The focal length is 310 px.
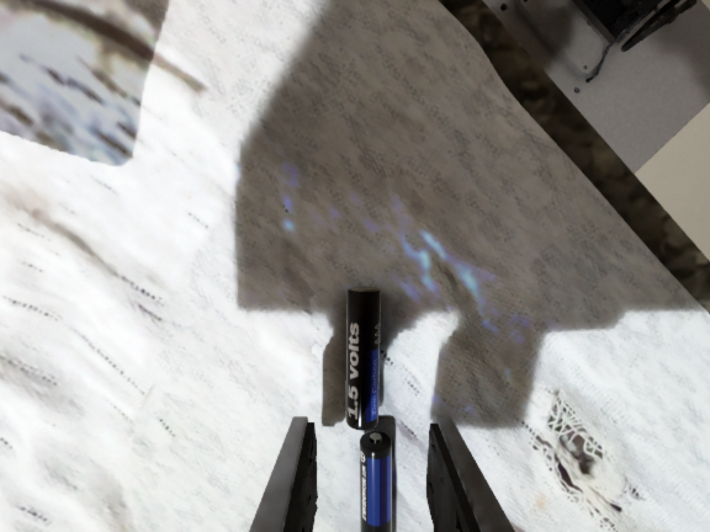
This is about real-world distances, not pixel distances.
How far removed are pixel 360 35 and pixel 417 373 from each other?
0.106m

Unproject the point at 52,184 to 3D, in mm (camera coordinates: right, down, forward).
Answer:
(-94, -25, 96)

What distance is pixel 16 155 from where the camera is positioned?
3.73 inches

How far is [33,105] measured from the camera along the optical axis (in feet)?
0.299

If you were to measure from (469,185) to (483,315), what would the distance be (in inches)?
1.65

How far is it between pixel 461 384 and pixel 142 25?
5.74 inches

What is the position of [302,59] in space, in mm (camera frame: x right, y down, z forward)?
(-15, -62, 93)

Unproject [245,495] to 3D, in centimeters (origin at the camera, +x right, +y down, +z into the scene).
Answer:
(-3.7, 7.9, 10.7)

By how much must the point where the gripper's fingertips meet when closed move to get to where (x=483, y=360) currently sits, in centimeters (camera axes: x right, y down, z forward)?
(3.8, -2.3, 1.6)

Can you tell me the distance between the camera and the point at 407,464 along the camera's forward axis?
10.5cm

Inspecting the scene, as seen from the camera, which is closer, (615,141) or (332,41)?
(332,41)

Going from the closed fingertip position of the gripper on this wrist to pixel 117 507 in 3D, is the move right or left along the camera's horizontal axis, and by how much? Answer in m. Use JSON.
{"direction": "left", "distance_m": 0.086}

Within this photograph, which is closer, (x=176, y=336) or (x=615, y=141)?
(x=176, y=336)

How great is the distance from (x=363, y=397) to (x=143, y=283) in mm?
78

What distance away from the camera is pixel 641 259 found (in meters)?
0.100

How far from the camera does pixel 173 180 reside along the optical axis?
9.6 centimetres

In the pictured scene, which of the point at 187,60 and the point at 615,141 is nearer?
the point at 187,60

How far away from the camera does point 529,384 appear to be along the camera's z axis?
101mm

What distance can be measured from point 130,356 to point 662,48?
32.91 inches

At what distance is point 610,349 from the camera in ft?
0.333

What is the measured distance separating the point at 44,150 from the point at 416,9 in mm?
120

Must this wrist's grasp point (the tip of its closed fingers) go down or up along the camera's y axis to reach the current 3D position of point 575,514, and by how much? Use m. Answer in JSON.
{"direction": "down", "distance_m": 0.031}

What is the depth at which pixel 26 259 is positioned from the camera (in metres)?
0.097

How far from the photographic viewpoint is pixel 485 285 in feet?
0.323

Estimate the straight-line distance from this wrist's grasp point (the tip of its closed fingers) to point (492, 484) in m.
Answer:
0.049
